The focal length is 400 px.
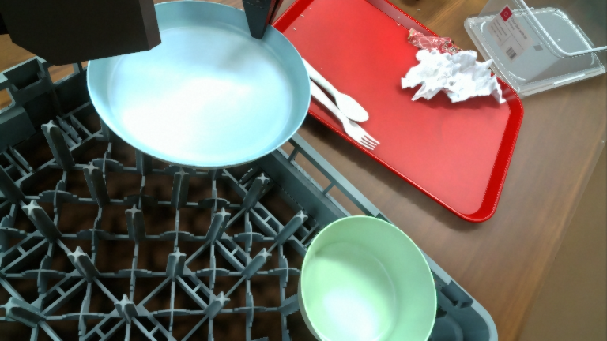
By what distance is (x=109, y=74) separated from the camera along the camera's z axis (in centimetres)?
34.4

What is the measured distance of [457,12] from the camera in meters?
0.780

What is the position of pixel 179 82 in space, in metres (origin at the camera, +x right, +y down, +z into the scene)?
(-0.111, -0.079, 0.359)

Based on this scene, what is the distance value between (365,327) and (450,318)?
12.2cm

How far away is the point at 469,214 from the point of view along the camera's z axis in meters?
0.566

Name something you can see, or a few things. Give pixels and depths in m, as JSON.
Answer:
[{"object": "light blue plate", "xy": [201, 63], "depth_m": 0.376}, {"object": "white fork", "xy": [357, 133], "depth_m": 0.561}, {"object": "gray dishwasher rack", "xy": [295, 191], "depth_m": 0.460}, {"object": "white spoon", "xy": [341, 100], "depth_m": 0.572}, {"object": "white crumpled napkin", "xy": [477, 85], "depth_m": 0.655}, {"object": "clear lid", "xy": [560, 84], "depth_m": 0.784}]

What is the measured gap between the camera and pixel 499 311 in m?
0.518

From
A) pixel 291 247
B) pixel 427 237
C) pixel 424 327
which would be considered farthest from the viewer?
pixel 427 237

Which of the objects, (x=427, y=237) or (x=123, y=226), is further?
(x=427, y=237)

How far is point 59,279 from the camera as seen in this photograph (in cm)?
38.1

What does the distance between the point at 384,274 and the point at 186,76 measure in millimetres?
259

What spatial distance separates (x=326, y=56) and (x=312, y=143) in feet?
0.510

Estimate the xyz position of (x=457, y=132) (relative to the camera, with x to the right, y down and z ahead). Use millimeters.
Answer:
(240, -60, 629)

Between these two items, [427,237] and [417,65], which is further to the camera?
[417,65]

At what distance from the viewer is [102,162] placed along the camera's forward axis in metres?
0.409

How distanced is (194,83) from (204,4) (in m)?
0.087

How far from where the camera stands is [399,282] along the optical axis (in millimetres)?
371

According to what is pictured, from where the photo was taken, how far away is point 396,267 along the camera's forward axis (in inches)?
14.65
